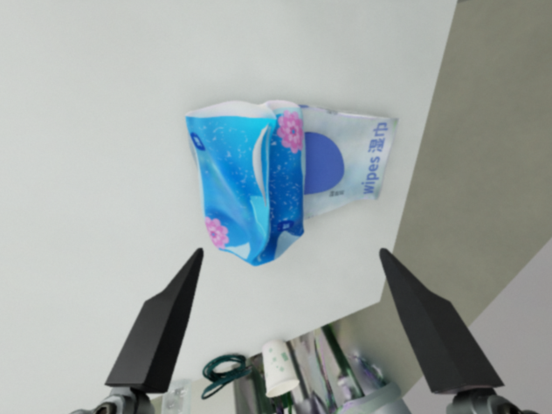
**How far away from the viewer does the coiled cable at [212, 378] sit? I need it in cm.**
45.1 centimeters

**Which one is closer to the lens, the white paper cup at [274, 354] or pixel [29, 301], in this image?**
pixel [29, 301]

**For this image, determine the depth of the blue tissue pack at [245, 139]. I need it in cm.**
15.4 centimeters

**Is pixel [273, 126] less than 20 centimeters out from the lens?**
yes

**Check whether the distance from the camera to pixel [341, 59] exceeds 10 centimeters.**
yes

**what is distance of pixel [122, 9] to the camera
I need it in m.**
0.134 meters

